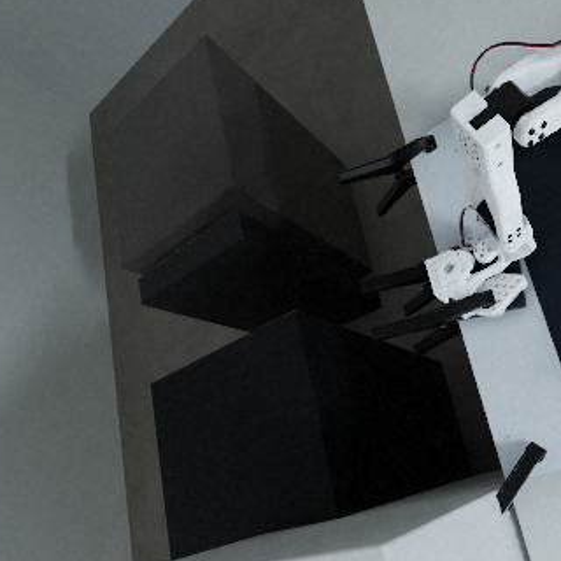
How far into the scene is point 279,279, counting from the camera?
Its depth is about 1225 millimeters.
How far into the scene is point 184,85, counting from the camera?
Its depth is about 1339 millimeters.
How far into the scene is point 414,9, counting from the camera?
Its depth is about 765 millimeters.
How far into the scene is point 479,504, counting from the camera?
Its depth is about 386 millimeters.
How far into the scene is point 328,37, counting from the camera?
Its depth is about 2030 millimeters.
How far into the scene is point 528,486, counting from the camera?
Its depth is about 437 millimeters.
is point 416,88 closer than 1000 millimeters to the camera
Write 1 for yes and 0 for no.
1
